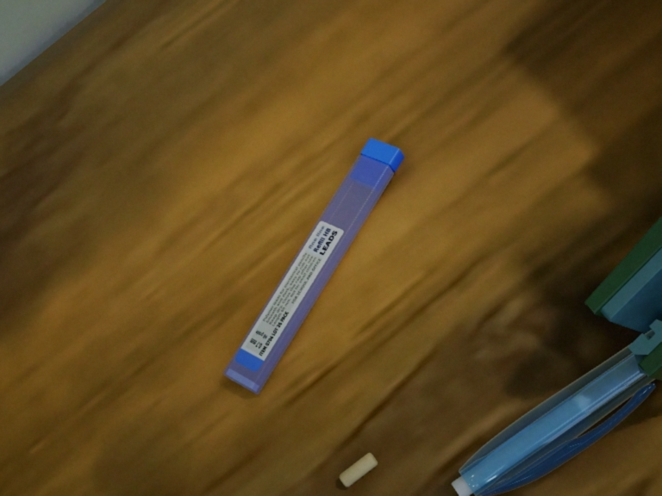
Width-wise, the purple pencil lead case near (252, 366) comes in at 1 centimetre.
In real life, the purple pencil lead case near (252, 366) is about 7 centimetres long.
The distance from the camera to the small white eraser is 26 centimetres.
